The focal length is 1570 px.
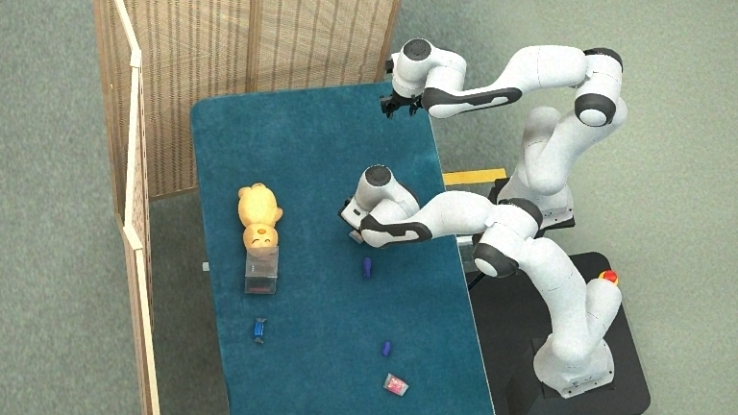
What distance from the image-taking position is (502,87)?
155.07 inches

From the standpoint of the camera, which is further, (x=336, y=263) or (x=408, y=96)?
(x=336, y=263)

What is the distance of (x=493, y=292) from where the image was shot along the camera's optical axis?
5042 mm

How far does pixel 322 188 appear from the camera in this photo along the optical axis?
4510 mm

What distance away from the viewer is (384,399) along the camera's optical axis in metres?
4.25

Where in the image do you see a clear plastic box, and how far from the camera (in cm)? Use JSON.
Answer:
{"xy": [257, 281], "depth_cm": 428.0}

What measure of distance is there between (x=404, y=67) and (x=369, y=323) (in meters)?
0.76

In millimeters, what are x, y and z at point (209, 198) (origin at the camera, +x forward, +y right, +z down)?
(4458, -454, -26)

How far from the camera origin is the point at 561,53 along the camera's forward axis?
3.90m

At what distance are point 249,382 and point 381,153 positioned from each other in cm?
80.6

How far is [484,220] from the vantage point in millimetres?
3901

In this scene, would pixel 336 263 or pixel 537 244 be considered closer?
pixel 537 244

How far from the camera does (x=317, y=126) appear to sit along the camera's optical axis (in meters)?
4.60

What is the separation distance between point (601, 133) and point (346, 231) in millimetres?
824

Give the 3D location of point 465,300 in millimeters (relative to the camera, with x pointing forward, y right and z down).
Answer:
(4407, 271, 260)

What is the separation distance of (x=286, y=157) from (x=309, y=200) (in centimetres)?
15.2

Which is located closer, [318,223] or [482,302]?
[318,223]

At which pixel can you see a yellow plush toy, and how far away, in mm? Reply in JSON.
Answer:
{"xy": [255, 208], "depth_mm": 4357}

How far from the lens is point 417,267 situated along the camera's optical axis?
443.5 cm
